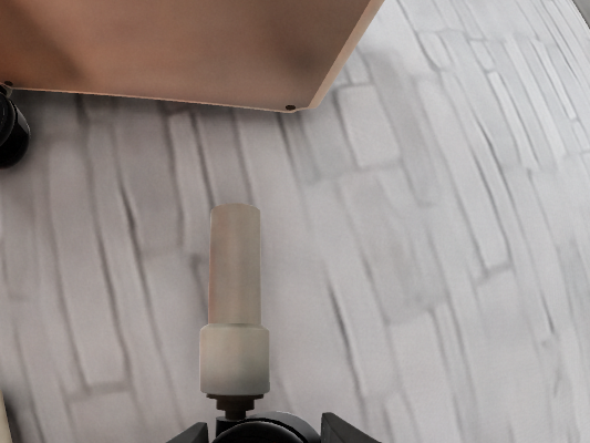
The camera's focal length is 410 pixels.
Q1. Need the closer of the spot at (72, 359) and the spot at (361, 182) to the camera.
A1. spot at (72, 359)

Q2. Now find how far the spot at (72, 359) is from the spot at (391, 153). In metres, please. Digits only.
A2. 0.175

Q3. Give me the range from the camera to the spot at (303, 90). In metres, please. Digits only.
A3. 0.153

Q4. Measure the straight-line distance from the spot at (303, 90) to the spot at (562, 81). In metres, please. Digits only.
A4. 0.227

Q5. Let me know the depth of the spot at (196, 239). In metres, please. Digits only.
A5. 0.169

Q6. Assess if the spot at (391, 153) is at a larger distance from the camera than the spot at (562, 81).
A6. no

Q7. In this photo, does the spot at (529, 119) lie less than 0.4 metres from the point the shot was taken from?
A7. yes

